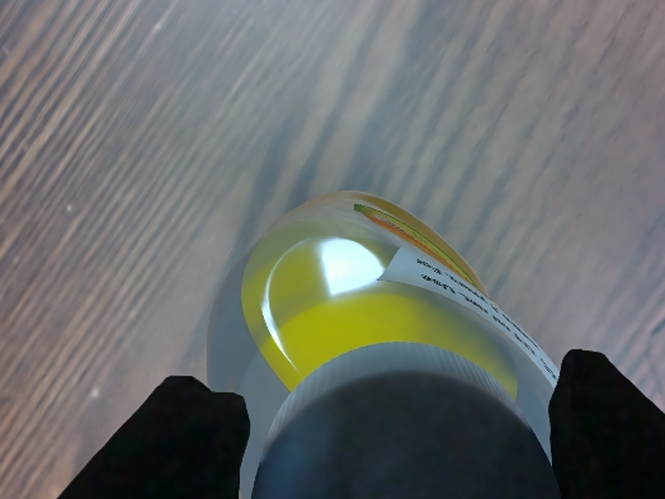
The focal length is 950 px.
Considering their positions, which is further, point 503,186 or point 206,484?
point 503,186

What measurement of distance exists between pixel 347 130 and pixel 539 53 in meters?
0.062

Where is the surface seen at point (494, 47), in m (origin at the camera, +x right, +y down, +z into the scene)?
(0.048, -0.060, 0.283)

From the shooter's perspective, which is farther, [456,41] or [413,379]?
[456,41]

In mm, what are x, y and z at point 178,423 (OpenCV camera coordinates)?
(-13, 15, 83)

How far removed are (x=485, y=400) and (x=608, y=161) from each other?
0.210m

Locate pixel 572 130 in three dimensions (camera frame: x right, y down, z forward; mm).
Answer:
(72, -36, 283)

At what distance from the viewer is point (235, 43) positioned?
0.284 m

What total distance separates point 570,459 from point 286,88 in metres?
0.214

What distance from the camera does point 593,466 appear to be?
0.246 ft

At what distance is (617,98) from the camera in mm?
283

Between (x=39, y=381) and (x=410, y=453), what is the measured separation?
0.749 feet

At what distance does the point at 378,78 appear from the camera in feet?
0.931

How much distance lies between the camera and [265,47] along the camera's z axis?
284mm

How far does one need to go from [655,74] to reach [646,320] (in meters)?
0.074

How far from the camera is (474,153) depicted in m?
0.284

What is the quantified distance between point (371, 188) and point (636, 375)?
0.098 metres

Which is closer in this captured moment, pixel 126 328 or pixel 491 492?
pixel 491 492

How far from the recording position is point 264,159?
0.286 meters

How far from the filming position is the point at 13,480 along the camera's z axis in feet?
0.961

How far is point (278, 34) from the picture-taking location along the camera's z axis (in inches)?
11.17
